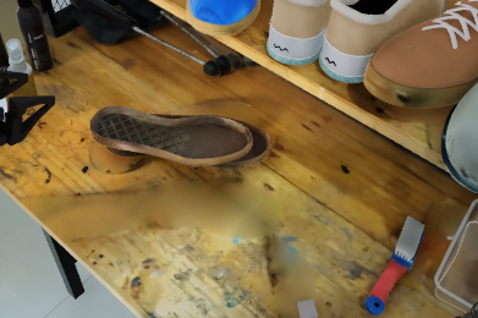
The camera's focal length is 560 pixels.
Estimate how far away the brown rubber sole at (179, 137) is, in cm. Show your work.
Physical span ≈ 25.9 cm
Opposite edges: (90, 129), (251, 145)
Apparent span = √((251 − 90)² + (145 − 129)²) = 162 px
Depth = focal length × physical span / apparent span = 560 × 25.9 / 162 = 89.5 cm
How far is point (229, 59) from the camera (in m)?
1.030
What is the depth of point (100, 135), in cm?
90.1
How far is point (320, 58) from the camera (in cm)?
66.6
